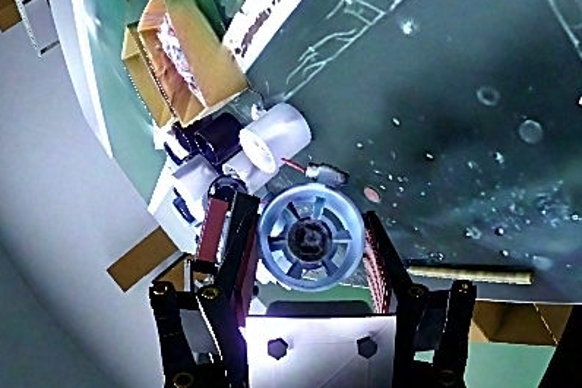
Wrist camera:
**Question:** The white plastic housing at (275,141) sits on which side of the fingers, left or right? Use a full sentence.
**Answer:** The side of the gripper that the white plastic housing at (275,141) is on is the left.

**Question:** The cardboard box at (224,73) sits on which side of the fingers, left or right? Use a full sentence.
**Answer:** The side of the gripper that the cardboard box at (224,73) is on is the left.

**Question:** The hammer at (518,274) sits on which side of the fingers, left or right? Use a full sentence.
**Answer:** The side of the gripper that the hammer at (518,274) is on is the right.

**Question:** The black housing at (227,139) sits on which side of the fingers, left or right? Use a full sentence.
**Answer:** The side of the gripper that the black housing at (227,139) is on is the left.

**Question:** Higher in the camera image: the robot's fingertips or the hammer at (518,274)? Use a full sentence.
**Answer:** The robot's fingertips are higher in the camera image.

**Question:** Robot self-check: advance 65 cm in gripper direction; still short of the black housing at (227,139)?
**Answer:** Nope.

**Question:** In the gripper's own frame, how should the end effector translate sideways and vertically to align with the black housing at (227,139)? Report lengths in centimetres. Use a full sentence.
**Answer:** To line the gripper up with the black housing at (227,139) in its own frame, it should move 11.1 cm left and 2.7 cm down.

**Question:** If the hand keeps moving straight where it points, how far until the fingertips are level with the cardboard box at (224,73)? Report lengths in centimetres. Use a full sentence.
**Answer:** The gripper's remaining advance to be level with the cardboard box at (224,73) is 23.4 cm.

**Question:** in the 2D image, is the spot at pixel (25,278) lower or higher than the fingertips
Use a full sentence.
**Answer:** The spot at pixel (25,278) is lower in the 2D image.

